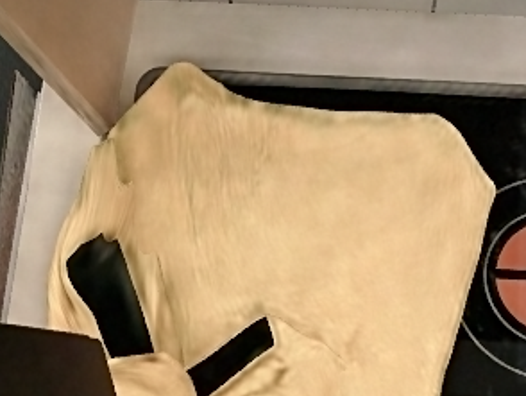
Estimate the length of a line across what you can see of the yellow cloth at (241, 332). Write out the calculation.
Actual size ≈ 17.2 cm
Opposite edges: (46, 284), (441, 383)
Size in the image = √((441 - 46)² + (383 - 284)²) = 407 px
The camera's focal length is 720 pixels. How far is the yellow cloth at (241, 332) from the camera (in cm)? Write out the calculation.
Depth = focal length × actual size / size in the image = 720 × 17.2 / 407 = 30.4 cm
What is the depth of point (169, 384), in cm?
27.2
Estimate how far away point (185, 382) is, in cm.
27.7
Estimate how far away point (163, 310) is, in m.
0.307
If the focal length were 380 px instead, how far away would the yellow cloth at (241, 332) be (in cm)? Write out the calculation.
Depth = focal length × actual size / size in the image = 380 × 17.2 / 407 = 16.1 cm
